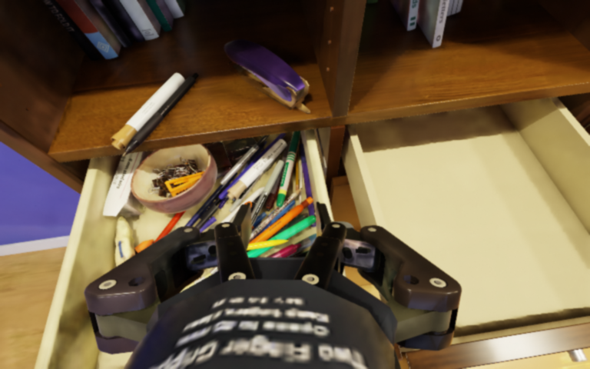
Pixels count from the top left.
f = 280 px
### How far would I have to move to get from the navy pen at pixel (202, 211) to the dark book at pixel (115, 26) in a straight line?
27.9 cm

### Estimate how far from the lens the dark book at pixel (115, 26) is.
Somewhere near 38.6 cm.

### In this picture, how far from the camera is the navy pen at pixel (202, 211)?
Estimated at 39.8 cm.

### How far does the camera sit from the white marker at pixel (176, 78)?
Somewhere near 35.2 cm.

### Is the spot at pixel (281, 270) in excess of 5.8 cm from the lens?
yes

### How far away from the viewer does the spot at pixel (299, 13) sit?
Approximately 43.6 cm.

